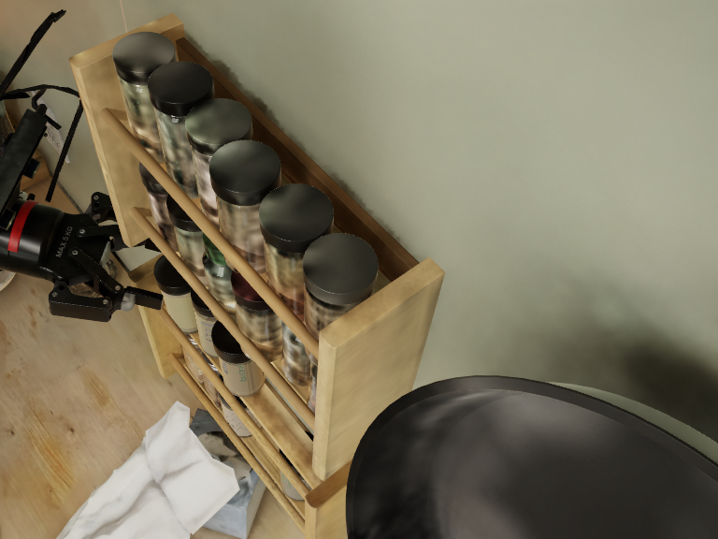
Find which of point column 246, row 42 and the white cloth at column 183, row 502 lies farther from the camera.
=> The white cloth at column 183, row 502
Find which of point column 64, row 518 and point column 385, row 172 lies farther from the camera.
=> Point column 64, row 518
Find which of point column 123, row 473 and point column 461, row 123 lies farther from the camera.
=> Point column 123, row 473
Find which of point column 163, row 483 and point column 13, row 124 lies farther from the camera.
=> Point column 13, row 124
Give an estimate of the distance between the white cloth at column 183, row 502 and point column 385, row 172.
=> 62.5 cm
